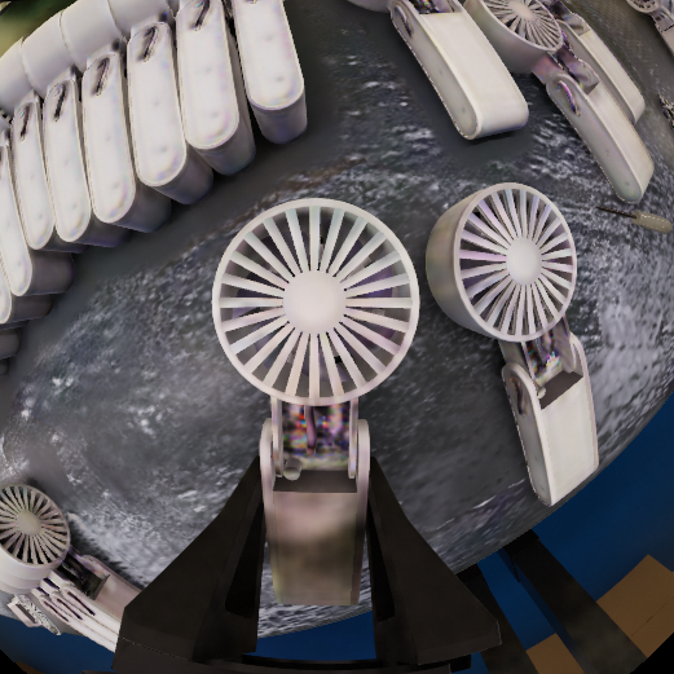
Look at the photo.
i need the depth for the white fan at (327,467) 11.9cm.
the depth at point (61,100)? 8.9cm.
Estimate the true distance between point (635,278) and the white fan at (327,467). 22.8cm.
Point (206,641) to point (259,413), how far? 11.2cm.
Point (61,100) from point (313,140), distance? 14.0cm.
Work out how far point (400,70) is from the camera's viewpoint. 13.9cm.
